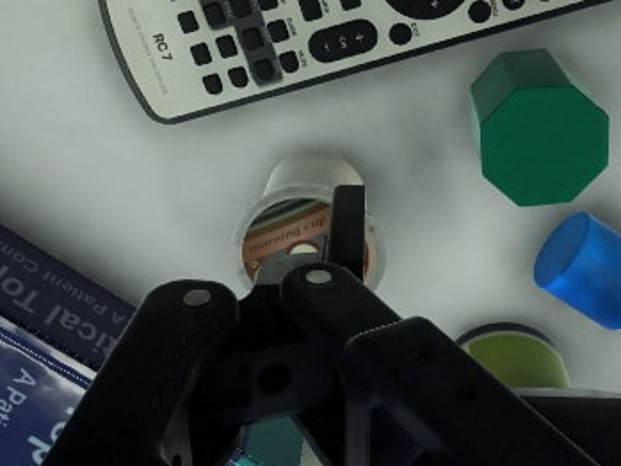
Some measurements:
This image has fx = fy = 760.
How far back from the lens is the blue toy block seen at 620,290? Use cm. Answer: 25.6
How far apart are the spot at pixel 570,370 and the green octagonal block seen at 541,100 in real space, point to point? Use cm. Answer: 13.7
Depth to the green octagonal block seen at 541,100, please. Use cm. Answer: 21.7
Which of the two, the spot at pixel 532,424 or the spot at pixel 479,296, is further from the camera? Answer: spot at pixel 479,296
